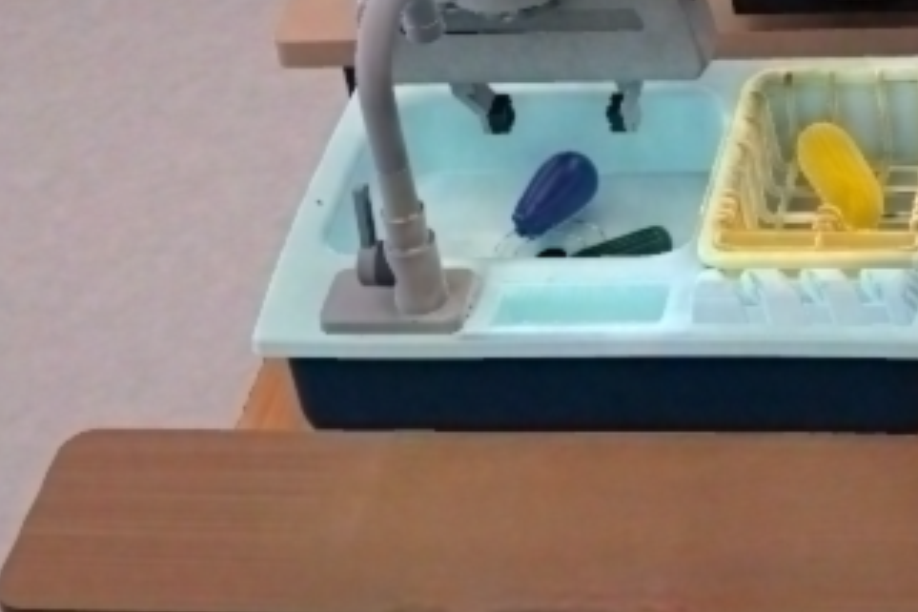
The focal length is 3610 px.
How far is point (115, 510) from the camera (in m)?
1.830
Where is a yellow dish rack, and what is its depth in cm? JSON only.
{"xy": [796, 244], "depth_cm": 193.7}
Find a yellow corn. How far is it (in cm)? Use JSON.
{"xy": [847, 187], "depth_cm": 199.0}
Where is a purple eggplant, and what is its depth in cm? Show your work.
Pixel: (547, 190)
Opposite edges: (515, 234), (588, 160)
Apparent span = √((588 − 515)² + (234 − 160)²) = 104 px
Physical span ≈ 6.0 cm
Depth = focal length × physical span ÷ apparent span = 3610 × 6.0 ÷ 104 = 208.3 cm
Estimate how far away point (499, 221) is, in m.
2.100
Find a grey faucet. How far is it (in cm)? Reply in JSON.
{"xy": [378, 307], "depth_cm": 193.9}
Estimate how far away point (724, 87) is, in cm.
206.7
